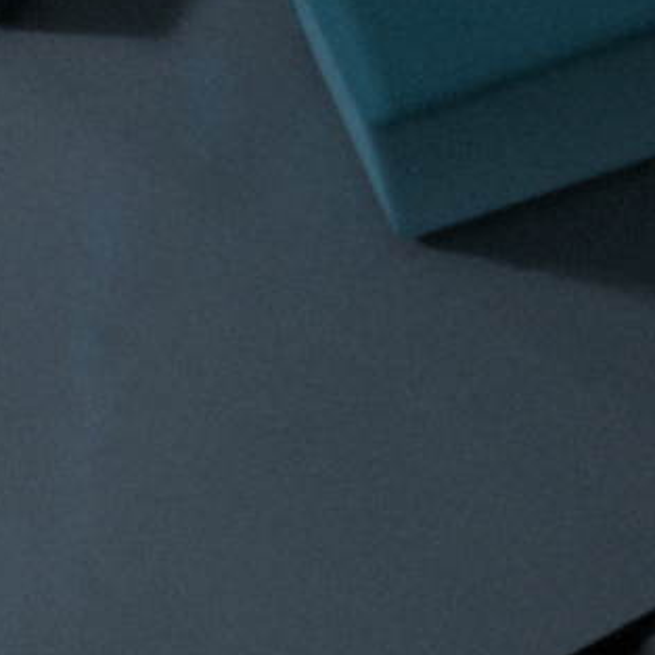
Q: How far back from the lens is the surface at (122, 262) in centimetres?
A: 55.0 centimeters
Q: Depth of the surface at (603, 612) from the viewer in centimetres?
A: 50.8 centimeters
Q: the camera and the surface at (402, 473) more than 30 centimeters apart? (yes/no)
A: Yes
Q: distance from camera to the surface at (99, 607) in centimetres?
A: 53.0 centimeters
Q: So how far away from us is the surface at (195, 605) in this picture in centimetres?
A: 52.6 centimeters
